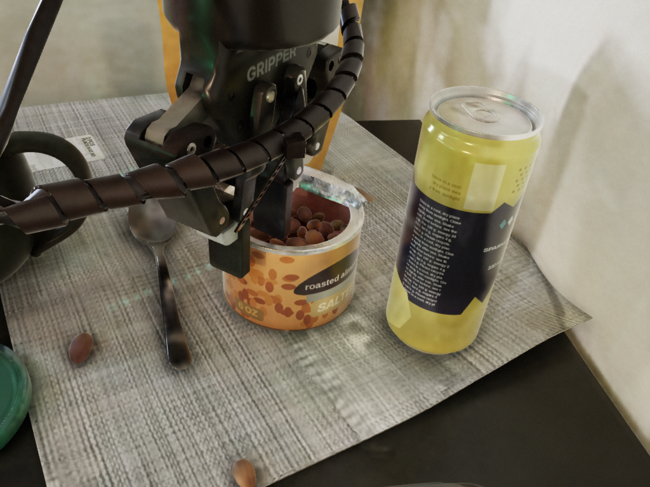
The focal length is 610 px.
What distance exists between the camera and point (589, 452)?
31.6cm

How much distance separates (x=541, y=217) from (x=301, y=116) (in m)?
0.243

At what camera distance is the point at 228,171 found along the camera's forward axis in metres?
0.222

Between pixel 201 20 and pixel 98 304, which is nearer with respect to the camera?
pixel 201 20

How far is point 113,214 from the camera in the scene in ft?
1.455

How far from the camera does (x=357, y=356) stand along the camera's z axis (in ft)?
1.159

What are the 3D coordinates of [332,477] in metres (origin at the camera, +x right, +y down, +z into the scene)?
(0.004, 0.113, 0.293)

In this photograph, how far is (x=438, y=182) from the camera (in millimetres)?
289

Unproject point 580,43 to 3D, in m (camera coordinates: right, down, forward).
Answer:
(0.155, -0.122, 0.370)

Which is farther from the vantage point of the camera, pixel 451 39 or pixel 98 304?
pixel 451 39

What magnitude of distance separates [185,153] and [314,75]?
111 millimetres

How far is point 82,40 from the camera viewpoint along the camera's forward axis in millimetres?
616

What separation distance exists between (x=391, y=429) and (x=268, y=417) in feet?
0.213

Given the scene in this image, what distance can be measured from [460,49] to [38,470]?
0.454 metres

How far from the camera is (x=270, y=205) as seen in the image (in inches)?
13.23

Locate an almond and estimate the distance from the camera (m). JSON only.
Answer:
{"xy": [77, 352], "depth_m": 0.330}

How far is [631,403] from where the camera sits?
341 mm

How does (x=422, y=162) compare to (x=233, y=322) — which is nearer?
(x=422, y=162)

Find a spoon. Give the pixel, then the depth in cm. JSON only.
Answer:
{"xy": [142, 223], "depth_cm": 43.0}

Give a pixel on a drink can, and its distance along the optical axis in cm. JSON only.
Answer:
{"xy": [459, 151], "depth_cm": 27.4}
